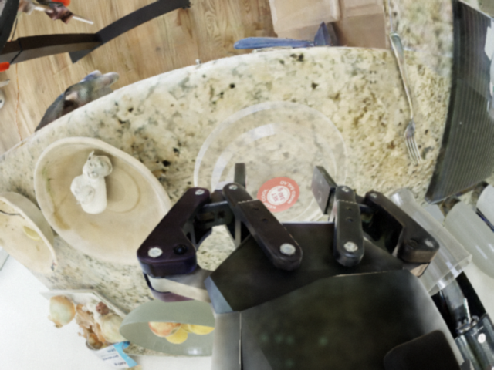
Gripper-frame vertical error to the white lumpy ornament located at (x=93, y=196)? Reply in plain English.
In the gripper's own frame, the white lumpy ornament located at (x=93, y=196)'s up/down displacement from the approach line is 4.9 centimeters down.

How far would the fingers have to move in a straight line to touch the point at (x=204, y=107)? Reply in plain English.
The straight-line distance between the gripper tips and the point at (x=204, y=107) is 12.2 centimeters.

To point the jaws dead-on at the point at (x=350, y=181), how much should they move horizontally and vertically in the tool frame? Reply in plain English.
The end effector points straight at the point at (x=350, y=181) after shifting 13.6 centimeters to the right and 7.0 centimeters down.

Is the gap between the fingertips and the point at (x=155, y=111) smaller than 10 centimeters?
no

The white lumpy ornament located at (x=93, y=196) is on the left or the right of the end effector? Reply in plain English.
In the photo, the white lumpy ornament located at (x=93, y=196) is found to the left of the gripper.

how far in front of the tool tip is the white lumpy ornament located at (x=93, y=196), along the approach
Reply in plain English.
Along the gripper's pointing direction, the white lumpy ornament located at (x=93, y=196) lies ahead of the fingertips by 4.6 centimeters.

